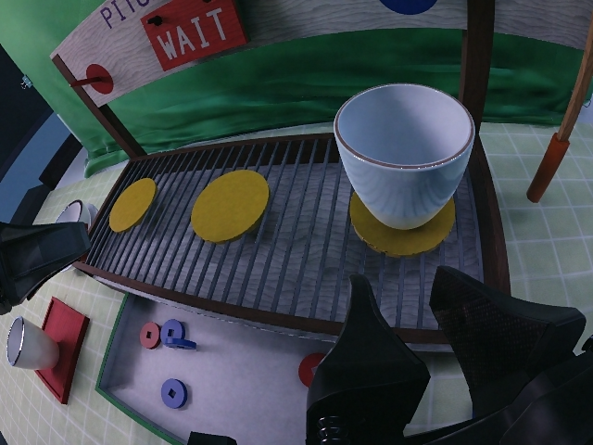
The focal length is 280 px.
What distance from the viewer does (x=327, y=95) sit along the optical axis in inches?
13.77

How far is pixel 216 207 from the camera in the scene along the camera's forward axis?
0.234m

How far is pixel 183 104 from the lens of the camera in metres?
0.382

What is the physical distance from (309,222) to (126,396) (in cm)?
26.3

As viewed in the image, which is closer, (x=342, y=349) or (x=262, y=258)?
(x=342, y=349)

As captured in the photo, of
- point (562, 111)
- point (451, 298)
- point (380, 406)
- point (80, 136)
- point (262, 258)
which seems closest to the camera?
point (380, 406)

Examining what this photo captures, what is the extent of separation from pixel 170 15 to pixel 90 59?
137 millimetres

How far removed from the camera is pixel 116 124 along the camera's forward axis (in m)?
0.299

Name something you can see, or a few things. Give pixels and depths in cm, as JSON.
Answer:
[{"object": "blue coin", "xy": [170, 386], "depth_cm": 21.4}, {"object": "white cup", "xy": [26, 355], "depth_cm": 21.1}, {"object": "rake", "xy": [534, 193], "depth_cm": 18.8}, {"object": "red tray", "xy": [64, 324], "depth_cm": 30.5}]

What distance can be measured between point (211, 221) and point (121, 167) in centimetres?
42.3

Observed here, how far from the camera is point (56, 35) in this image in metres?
0.285

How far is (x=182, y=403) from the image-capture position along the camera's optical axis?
204 mm

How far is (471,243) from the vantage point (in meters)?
0.186

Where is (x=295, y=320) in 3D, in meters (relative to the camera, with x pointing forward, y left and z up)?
(0.163, 0.001, -0.060)

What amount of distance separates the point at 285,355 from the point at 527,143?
0.374m

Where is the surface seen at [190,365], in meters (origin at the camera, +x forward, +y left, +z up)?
(0.227, 0.101, -0.136)

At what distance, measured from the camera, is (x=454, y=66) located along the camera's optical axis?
260 mm

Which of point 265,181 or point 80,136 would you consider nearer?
point 265,181
